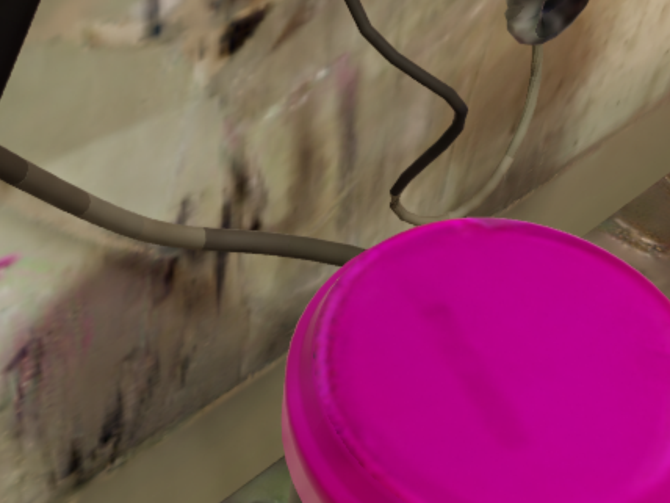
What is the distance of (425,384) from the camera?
0.298 m

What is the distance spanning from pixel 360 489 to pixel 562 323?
7.9 centimetres

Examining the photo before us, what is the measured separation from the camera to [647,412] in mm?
298

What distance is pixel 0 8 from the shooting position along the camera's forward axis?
364mm

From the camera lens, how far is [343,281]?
0.322 m

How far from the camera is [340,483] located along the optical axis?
11.25 inches

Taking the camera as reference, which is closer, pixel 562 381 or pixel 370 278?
pixel 562 381

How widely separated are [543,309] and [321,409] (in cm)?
7.4

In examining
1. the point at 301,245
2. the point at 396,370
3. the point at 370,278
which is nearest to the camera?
the point at 396,370

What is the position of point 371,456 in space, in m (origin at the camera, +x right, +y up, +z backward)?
(0.009, -0.052, -0.281)

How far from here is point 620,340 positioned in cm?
31.4

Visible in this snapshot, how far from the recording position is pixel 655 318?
0.321 meters

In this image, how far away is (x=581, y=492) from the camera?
0.915 feet

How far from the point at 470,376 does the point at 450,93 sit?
173mm

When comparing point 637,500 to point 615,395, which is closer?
point 637,500

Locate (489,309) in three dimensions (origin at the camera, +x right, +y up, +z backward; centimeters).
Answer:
(4.4, -1.7, -31.9)

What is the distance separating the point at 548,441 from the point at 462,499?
3.0 cm
